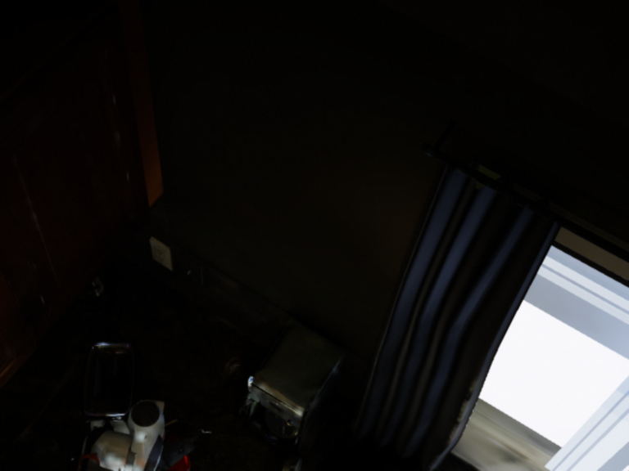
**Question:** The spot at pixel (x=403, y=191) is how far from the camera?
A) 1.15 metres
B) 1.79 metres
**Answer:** B) 1.79 metres

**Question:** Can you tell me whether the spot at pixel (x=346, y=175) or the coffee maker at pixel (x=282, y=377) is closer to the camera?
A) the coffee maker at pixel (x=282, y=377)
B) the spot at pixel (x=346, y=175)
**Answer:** B) the spot at pixel (x=346, y=175)

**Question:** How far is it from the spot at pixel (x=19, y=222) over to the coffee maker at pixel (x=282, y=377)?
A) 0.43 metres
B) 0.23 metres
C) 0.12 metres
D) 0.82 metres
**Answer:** D) 0.82 metres

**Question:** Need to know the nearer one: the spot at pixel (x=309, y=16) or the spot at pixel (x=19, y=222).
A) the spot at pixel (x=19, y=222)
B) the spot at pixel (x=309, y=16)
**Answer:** B) the spot at pixel (x=309, y=16)

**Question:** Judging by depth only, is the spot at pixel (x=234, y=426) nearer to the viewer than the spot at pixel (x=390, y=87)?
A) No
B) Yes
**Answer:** A) No

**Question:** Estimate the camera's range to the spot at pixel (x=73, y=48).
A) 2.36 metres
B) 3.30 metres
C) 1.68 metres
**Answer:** C) 1.68 metres

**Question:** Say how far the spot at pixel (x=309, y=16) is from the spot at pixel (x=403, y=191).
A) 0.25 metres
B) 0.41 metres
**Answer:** B) 0.41 metres

